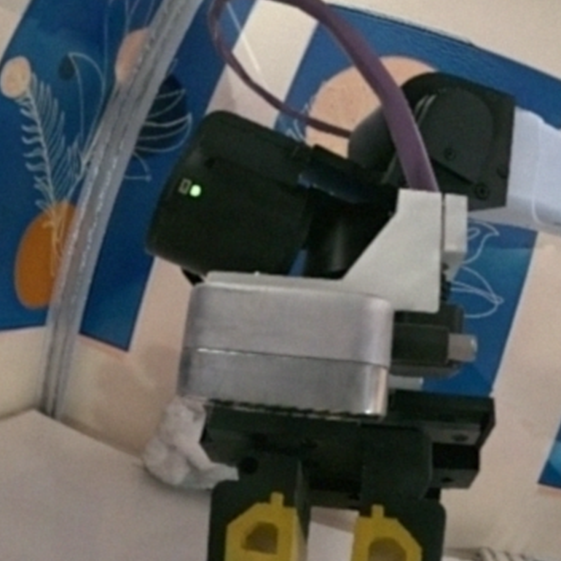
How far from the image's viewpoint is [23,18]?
0.443m

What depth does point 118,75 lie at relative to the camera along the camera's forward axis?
2.203 feet

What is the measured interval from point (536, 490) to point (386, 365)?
683mm

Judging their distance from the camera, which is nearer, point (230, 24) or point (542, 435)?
point (542, 435)

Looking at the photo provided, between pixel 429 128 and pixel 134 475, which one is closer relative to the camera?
pixel 429 128

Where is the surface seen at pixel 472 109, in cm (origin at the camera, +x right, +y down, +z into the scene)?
(7.8, -7.5, 18.2)

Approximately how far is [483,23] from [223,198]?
0.669m

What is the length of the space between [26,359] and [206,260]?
0.596 m

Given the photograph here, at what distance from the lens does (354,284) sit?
0.100m

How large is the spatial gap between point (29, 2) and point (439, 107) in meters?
0.510

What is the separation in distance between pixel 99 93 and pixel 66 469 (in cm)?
51.8

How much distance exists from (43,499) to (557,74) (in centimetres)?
90.5

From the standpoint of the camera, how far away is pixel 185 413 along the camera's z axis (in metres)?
0.561

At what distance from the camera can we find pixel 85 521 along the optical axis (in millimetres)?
438

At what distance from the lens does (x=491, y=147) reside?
19.9cm

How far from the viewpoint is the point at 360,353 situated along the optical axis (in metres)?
0.084

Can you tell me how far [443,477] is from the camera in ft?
0.495

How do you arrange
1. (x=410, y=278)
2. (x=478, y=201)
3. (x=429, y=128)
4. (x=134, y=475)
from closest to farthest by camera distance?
(x=410, y=278)
(x=429, y=128)
(x=478, y=201)
(x=134, y=475)

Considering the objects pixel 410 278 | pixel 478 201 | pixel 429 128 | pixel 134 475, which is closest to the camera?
pixel 410 278

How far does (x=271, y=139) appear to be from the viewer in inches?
7.94

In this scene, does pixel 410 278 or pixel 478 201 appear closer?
pixel 410 278

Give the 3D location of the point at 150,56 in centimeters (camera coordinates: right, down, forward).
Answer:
(-21.2, -34.8, 67.6)

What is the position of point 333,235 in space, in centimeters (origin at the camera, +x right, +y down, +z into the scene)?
(2.4, -2.0, 21.2)
